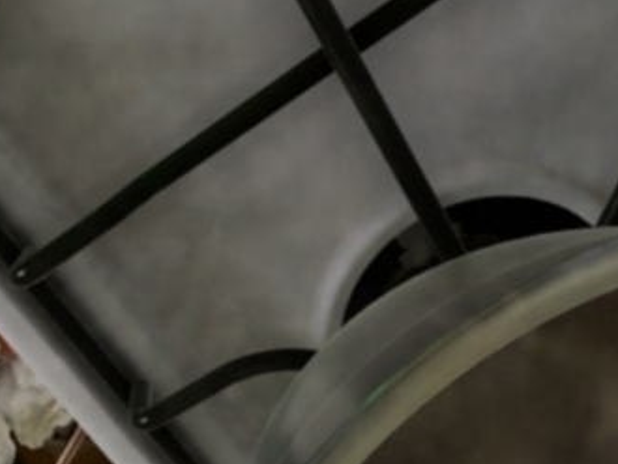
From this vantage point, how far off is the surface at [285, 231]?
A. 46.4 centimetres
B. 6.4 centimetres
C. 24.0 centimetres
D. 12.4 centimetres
C
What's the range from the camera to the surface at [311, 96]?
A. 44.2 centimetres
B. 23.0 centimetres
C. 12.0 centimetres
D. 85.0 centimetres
B
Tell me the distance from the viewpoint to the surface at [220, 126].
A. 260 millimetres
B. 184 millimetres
B
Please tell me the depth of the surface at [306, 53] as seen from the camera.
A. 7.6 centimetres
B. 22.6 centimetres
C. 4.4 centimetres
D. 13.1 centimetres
B
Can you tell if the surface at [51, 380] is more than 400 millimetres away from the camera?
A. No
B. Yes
A
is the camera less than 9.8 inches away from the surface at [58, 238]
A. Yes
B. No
A
